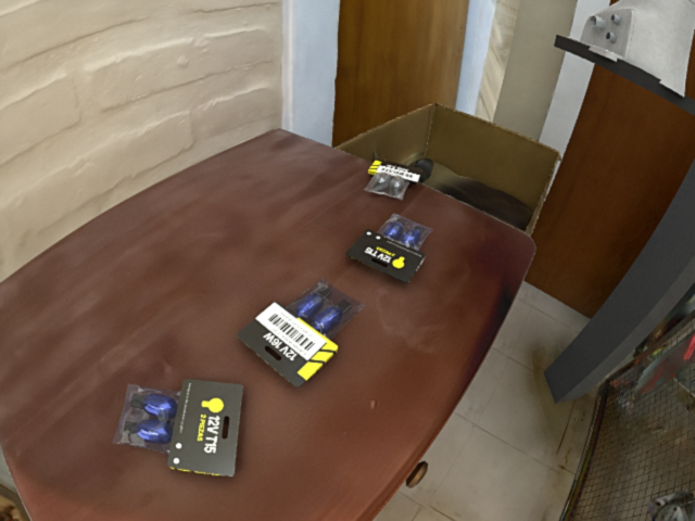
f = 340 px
Identify whichever of the grey wire grid rack at (605, 390) and the packet at (186, 419) lies farther from the camera.
Answer:
the grey wire grid rack
Depth of the surface at (528, 377) minus depth of the surface at (683, 323) (centimeters)?
Answer:
40.2 cm
How far is it from the grey wire grid rack at (605, 390) over to the packet at (186, 419) (centimeters)?
Answer:
143.5 cm
Find the distance between the surface at (649, 128) and the camera. I need it in centimeters.
Answer:
80.1 cm
